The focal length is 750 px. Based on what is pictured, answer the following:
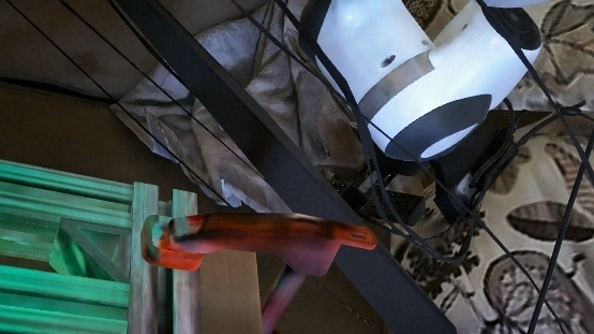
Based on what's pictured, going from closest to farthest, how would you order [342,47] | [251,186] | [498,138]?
[342,47] < [498,138] < [251,186]

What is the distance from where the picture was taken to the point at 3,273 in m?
0.363

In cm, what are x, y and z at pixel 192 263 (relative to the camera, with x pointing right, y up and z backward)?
(-5.6, -5.2, -40.1)

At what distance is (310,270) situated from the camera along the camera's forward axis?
0.426m

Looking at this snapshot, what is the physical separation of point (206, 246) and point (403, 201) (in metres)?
0.544

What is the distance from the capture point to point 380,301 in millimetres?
672

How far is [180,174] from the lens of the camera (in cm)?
101.0

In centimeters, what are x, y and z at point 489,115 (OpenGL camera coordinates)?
(31.6, 8.5, -123.0)

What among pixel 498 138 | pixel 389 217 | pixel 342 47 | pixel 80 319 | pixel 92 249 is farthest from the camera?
pixel 389 217

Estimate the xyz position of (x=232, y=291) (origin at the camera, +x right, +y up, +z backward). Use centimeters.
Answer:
(-4.0, -7.6, -45.7)

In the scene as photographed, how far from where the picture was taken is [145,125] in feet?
3.450

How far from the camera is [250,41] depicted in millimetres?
1091

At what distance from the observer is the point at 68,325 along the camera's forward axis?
35.7 centimetres

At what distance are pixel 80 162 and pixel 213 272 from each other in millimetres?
557

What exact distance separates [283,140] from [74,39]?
1.998 ft

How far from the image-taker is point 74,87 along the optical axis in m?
1.088

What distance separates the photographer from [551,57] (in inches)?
33.60

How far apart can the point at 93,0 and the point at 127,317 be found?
0.750 metres

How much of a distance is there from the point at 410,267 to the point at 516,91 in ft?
0.822

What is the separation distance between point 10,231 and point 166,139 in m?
0.507

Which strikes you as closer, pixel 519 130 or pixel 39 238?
pixel 39 238

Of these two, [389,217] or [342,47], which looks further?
[389,217]

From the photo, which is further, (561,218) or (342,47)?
(561,218)
